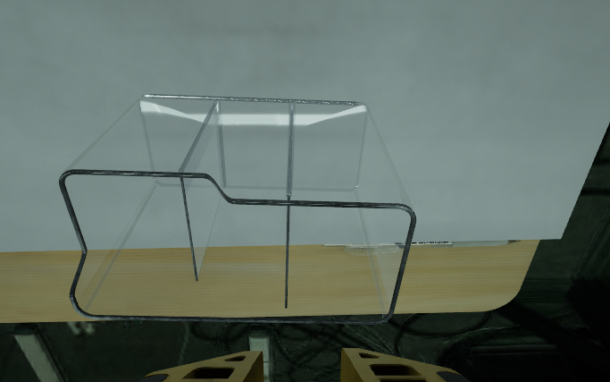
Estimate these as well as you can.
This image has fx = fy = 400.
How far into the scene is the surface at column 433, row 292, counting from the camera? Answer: 0.33 metres from the camera.
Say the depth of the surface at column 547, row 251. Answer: Maybe 1.16 metres.
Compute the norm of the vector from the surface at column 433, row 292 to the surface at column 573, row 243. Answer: Around 1.06 metres, point to point.
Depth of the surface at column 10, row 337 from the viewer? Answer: 1.32 metres or so.
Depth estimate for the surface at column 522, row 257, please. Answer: Roughly 0.31 metres from the viewpoint.
